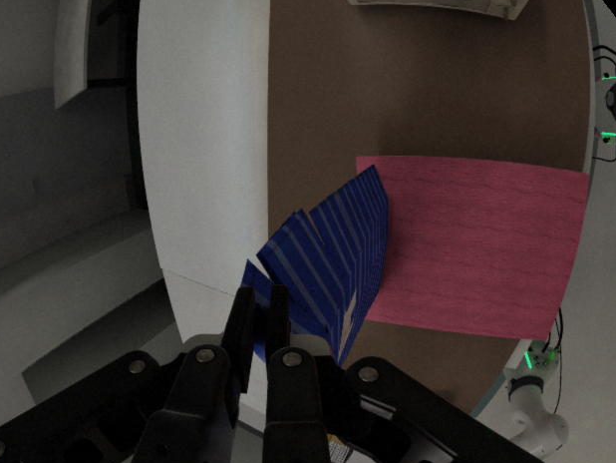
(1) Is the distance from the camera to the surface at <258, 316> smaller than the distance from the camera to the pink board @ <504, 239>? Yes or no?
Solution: Yes
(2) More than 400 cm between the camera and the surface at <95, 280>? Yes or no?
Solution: No
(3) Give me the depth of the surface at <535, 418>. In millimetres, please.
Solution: Its depth is about 426 mm.
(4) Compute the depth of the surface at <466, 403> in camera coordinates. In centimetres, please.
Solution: Maybe 71 cm.
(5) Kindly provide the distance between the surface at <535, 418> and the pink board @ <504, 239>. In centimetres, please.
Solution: 51 cm
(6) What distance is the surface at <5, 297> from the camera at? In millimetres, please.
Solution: Close to 866 mm.
